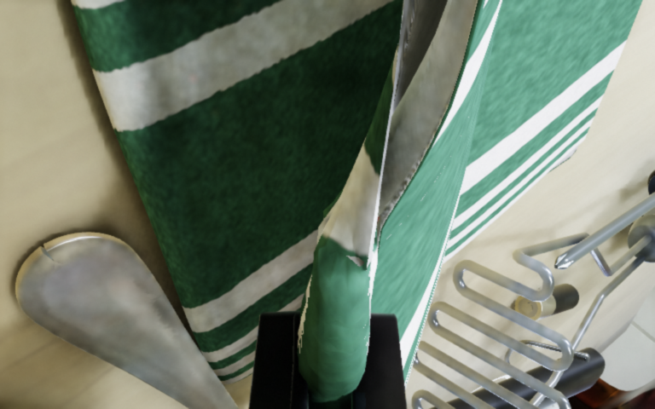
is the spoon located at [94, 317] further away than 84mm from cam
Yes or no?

yes

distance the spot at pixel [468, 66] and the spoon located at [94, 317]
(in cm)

8.6cm

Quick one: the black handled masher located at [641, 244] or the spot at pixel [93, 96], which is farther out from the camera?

the black handled masher located at [641, 244]

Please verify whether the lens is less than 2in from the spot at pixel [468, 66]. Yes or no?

no

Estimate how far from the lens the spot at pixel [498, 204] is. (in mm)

220mm

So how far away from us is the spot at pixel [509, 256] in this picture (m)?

0.298m

